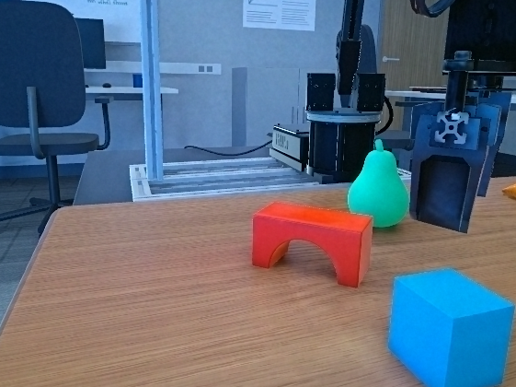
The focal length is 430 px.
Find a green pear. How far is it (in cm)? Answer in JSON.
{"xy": [391, 204], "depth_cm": 28.5}
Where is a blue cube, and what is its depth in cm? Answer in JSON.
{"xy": [425, 332], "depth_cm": 14.2}
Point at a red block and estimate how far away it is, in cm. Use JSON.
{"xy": [338, 236], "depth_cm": 20.9}
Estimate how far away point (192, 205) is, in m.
0.35
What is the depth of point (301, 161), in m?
0.60
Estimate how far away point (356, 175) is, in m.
0.54
